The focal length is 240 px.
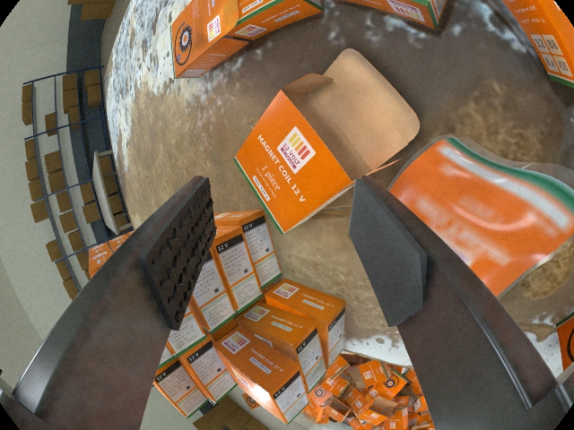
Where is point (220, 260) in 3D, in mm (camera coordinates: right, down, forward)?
(-79, 54, 270)

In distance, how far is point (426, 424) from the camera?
566 millimetres

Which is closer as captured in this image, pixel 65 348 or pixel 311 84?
pixel 65 348

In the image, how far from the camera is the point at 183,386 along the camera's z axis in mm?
230

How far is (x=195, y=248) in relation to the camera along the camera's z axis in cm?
6.8

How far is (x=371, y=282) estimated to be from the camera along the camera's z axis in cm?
6.8

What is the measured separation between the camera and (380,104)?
6.98 inches

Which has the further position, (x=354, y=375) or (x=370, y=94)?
(x=354, y=375)

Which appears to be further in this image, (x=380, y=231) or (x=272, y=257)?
(x=272, y=257)

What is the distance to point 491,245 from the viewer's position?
126 millimetres

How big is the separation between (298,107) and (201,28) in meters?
0.175

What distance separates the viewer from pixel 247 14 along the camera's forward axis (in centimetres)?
17.9

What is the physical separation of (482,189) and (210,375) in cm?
34.8

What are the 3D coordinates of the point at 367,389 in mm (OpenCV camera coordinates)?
(348, 756, 789)

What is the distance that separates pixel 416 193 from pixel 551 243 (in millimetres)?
118

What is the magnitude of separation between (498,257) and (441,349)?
0.156m

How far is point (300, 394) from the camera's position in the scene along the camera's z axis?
8.95 inches

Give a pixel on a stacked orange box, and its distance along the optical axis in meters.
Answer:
(204, 377), 0.237 meters
